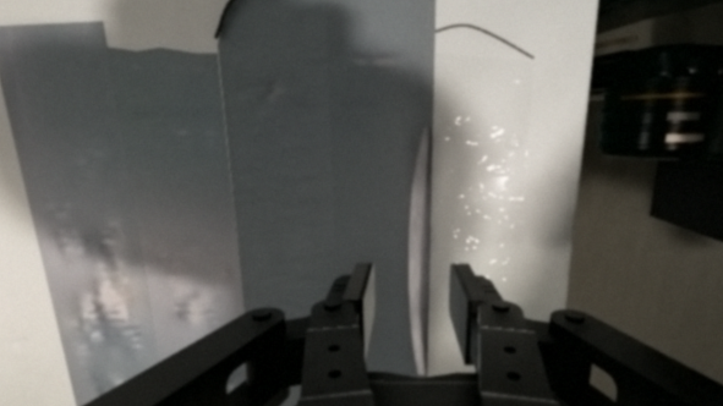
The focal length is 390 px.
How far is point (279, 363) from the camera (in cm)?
10.5
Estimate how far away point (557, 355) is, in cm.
10.3
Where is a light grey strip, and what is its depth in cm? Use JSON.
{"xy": [420, 203], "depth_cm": 19.3}
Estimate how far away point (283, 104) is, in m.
0.184
